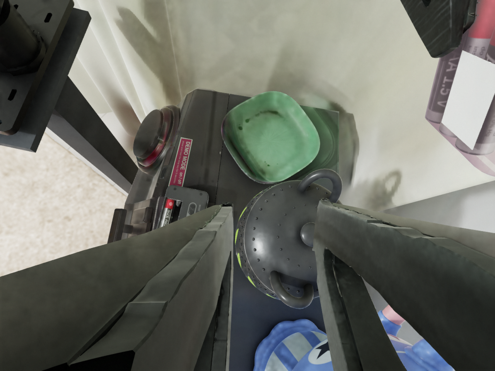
Question: From what the wrist cam shows, up or down to be dead-on the black pot at (246, 266)?
Answer: down

Question: lateral offset of the black pot at (246, 266) from the gripper fingers in millimetres?
Answer: 8 mm to the left

Question: Tell me whether the jaws would still fall short of the green bowl at (263, 142) once pushed 640 mm along their axis. Return a boolean.
Answer: false

